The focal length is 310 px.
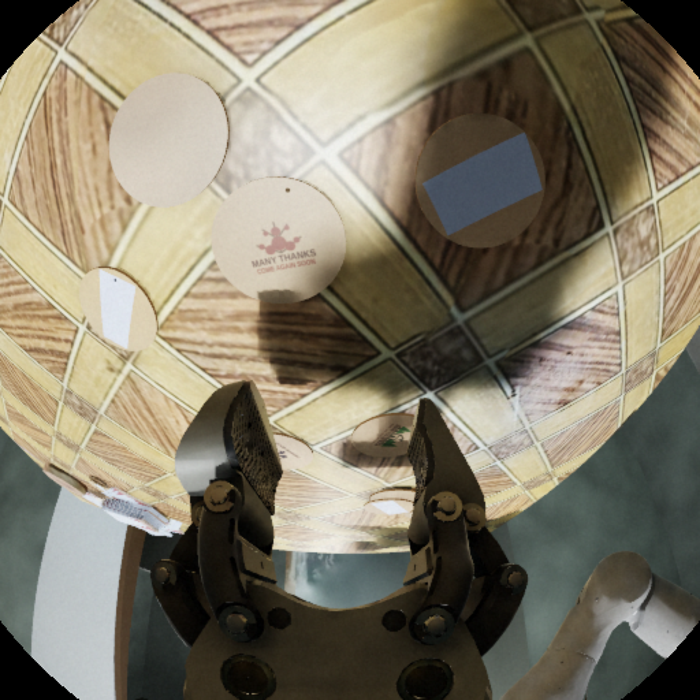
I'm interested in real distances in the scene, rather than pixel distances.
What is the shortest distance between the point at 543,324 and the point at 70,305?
26.6 centimetres

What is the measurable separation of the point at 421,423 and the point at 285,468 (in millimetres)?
163

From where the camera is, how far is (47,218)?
3.46 inches

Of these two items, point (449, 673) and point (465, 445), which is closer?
point (449, 673)

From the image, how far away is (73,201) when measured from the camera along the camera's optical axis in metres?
0.087

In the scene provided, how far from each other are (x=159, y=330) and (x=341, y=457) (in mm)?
154

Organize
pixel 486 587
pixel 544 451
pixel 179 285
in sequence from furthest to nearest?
pixel 544 451 > pixel 179 285 > pixel 486 587

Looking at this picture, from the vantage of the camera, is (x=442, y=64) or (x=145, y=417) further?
(x=145, y=417)

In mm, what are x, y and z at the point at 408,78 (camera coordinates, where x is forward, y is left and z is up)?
(71, -19, 89)

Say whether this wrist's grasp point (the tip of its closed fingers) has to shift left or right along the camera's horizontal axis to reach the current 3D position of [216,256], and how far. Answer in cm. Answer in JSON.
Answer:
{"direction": "left", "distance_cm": 5.0}

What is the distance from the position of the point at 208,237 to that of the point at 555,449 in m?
0.318

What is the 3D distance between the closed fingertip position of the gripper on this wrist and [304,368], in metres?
0.041

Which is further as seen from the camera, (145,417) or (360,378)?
(145,417)

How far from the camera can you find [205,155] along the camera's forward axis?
0.084 metres

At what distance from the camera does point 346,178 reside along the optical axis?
0.314ft

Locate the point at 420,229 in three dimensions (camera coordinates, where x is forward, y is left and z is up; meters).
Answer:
(0.109, -0.027, 0.046)

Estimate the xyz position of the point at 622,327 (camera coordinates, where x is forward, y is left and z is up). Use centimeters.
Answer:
(13.9, -17.4, 1.4)

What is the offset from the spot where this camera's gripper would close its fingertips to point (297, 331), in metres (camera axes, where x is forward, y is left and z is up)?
(0.018, 0.021, 0.029)

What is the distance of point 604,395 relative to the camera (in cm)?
18.5

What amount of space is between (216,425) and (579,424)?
276 millimetres

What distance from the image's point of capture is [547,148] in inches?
3.22

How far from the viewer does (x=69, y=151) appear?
7.1cm

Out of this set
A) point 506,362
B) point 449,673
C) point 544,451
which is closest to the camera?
point 449,673

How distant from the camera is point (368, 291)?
127 millimetres

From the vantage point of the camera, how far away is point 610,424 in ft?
0.715

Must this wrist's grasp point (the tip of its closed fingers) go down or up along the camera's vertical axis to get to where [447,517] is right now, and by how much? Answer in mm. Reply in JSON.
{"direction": "down", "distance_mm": 24}

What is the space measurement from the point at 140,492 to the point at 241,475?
386mm
